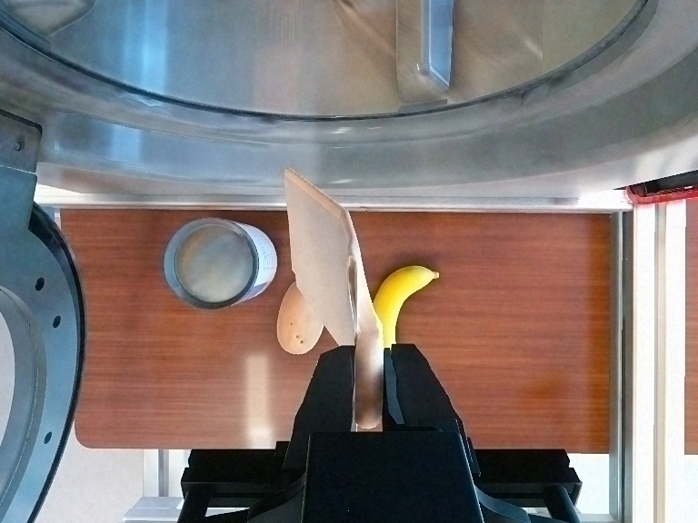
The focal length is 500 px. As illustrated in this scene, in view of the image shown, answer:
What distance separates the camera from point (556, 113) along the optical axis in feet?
0.807

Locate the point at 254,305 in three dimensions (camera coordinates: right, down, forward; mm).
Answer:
(-78, 37, 415)

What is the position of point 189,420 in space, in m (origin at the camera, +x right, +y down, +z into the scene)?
(-0.134, 0.134, 0.417)

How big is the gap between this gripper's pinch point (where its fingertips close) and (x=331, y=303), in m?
0.059

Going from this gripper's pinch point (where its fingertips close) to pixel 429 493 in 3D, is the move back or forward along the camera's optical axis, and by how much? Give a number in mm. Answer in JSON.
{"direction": "back", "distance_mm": 89}

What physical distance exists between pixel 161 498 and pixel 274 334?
0.178 m

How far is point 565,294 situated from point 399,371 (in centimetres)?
31.4

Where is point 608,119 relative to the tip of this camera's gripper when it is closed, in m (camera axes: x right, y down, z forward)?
(0.109, -0.101, 0.053)

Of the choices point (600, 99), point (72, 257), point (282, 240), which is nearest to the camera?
point (600, 99)

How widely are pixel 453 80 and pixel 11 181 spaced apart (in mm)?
227

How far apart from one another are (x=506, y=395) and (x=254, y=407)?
0.695ft

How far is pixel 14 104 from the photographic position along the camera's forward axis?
221 mm

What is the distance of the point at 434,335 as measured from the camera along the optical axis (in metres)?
0.415

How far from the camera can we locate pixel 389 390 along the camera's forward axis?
0.141 metres

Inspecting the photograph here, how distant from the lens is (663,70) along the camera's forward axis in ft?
0.603

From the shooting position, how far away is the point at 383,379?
0.510 ft

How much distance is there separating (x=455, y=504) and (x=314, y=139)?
266 mm

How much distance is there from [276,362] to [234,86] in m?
0.224

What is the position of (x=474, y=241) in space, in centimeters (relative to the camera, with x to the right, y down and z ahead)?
(10.5, -1.6, 41.4)

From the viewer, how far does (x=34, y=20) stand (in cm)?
19.7

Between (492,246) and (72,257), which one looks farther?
(492,246)

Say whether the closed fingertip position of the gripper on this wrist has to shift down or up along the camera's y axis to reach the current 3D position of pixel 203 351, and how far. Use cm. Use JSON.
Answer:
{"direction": "down", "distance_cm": 3.7}

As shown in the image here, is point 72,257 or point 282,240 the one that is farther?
point 282,240

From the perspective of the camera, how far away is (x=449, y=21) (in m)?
0.279

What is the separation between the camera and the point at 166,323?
41.5cm

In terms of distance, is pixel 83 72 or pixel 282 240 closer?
pixel 83 72

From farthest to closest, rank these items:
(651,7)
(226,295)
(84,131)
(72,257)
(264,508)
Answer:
1. (226,295)
2. (72,257)
3. (84,131)
4. (651,7)
5. (264,508)
